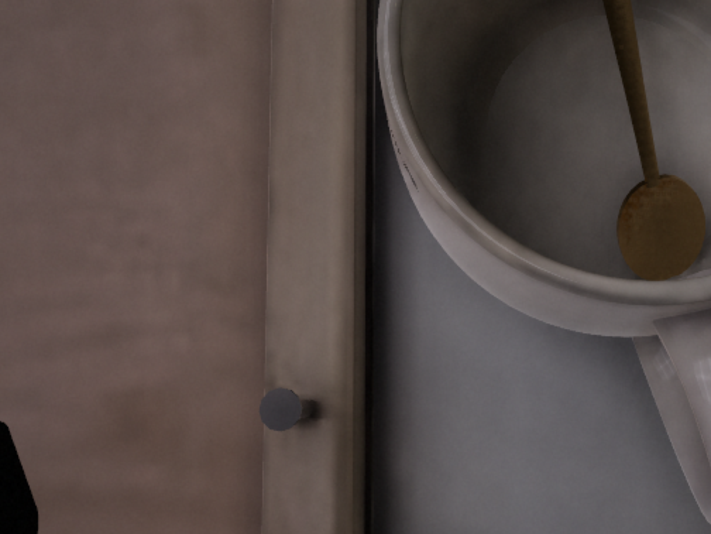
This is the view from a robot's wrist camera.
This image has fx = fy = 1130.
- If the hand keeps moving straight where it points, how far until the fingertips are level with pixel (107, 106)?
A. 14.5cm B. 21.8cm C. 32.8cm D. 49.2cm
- A.
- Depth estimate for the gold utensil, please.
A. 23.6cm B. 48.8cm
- A.
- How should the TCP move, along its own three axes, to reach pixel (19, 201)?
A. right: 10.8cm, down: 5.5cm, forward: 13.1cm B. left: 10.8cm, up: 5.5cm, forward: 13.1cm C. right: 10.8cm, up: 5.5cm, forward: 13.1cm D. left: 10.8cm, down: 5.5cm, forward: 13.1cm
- D.
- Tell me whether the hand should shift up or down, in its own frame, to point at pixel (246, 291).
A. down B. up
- A.
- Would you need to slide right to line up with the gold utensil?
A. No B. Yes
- B.
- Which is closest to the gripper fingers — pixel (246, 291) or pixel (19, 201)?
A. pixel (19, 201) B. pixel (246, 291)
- B.
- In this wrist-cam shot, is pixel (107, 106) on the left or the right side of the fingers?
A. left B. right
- A.
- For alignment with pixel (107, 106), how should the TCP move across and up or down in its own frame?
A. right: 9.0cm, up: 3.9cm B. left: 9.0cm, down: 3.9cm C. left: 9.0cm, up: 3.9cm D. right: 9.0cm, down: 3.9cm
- B.
